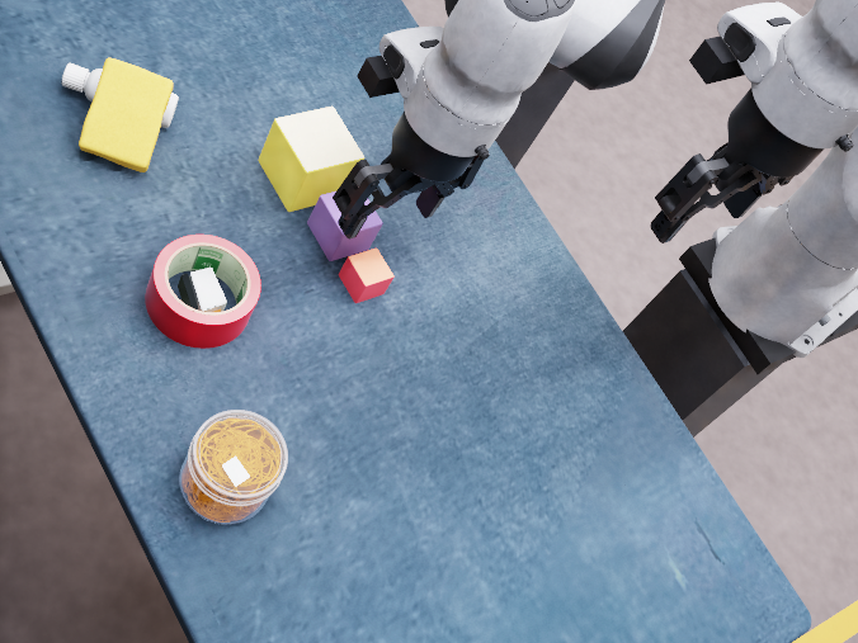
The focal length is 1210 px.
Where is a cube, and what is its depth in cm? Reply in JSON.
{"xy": [361, 285], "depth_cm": 122.3}
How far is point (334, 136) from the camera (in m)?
1.256
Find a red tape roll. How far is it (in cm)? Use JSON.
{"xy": [225, 260], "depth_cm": 117.0}
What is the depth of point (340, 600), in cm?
106.6
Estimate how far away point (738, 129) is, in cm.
94.7
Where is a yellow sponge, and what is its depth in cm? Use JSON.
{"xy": [116, 113], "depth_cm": 119.7}
